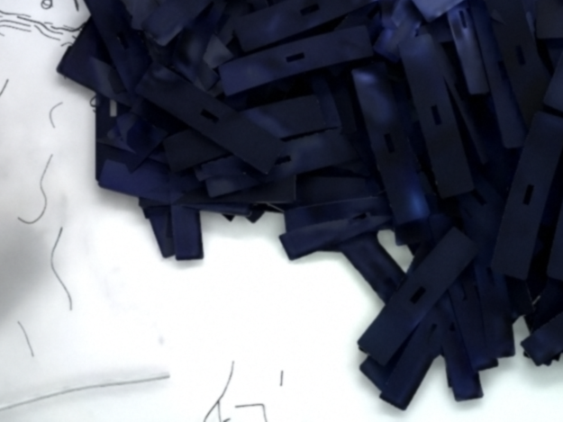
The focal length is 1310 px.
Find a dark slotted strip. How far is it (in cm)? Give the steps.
Location: (553, 131)
Opposite edges: (506, 275), (552, 115)
Size in the image = sqrt((552 - 506)^2 + (275 - 115)^2) = 166 px
Physical size ≈ 9.8 cm
Distance = focal length * physical size / size in the image = 1310 * 9.8 / 166 = 77.3 cm
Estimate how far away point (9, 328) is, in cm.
78.6
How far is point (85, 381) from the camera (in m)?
0.78
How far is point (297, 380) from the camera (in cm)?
77.4
